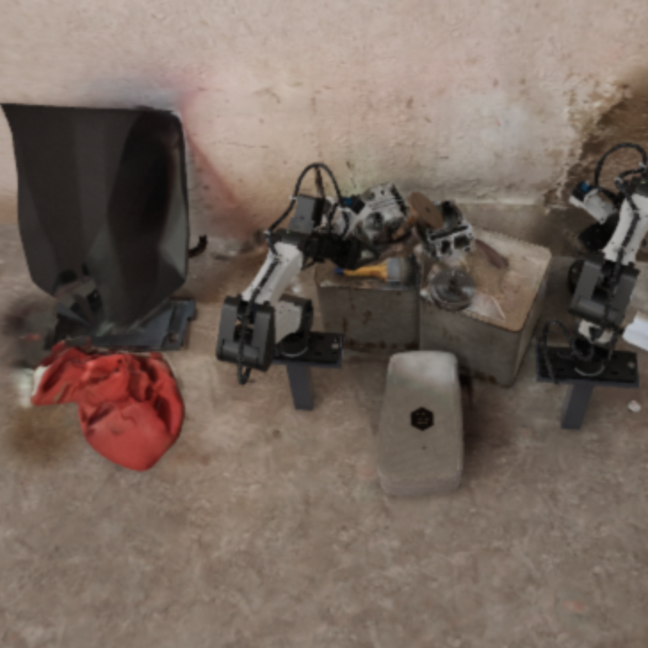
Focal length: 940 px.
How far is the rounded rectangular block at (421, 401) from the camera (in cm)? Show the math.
Physical span ≈ 32.3 cm
Endpoints: (421, 351), (421, 494)
Span in the image = 494 − 351 = 143 px
Distance from the camera = focal length × physical span ÷ span in the image = 940 × 32.3 ÷ 143 = 212.3 cm
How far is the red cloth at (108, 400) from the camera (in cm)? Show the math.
Physical span ≈ 24.2 cm
Endpoints: (83, 435), (145, 352)
Span in the image = √((145 − 83)² + (435 − 352)²) = 104 px
Distance from the camera = focal length × physical span ÷ span in the image = 940 × 24.2 ÷ 104 = 218.7 cm
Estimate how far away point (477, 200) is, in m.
2.312
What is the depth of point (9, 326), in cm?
239.8
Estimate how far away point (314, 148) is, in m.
2.226
